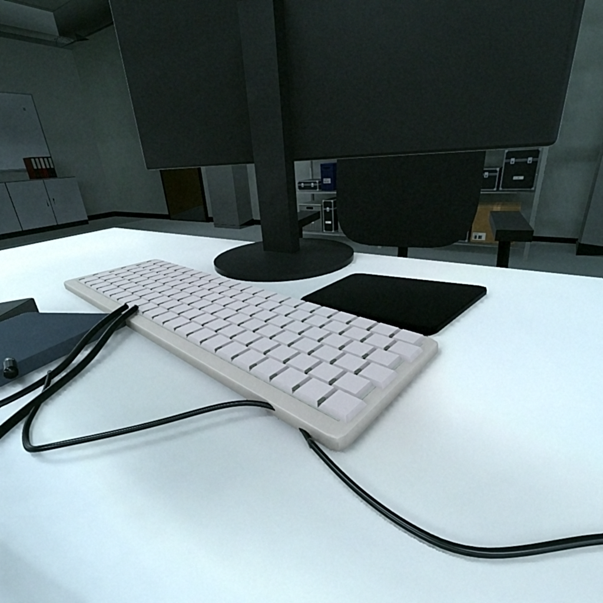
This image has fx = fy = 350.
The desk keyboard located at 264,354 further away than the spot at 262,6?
no
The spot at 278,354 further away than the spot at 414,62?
no
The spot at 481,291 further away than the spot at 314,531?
yes
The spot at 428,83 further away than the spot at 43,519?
yes
